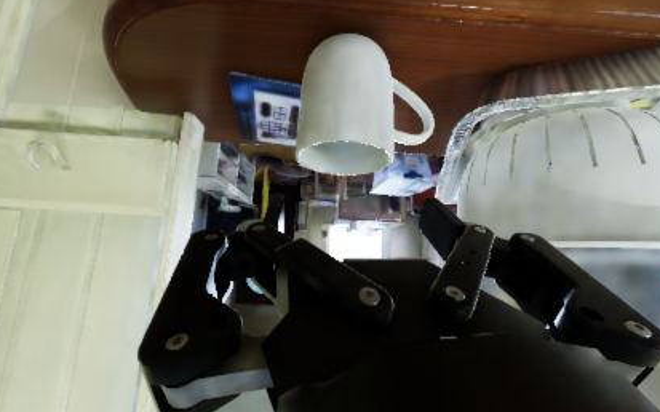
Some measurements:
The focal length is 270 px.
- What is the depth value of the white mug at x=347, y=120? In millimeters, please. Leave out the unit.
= 190
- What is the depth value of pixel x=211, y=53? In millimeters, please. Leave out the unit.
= 246
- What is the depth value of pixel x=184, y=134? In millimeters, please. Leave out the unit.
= 338
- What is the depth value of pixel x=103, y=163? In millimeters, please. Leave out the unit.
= 322
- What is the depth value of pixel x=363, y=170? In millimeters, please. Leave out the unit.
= 259
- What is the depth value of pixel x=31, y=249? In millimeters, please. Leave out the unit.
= 314
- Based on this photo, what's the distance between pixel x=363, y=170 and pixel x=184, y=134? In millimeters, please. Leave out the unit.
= 241
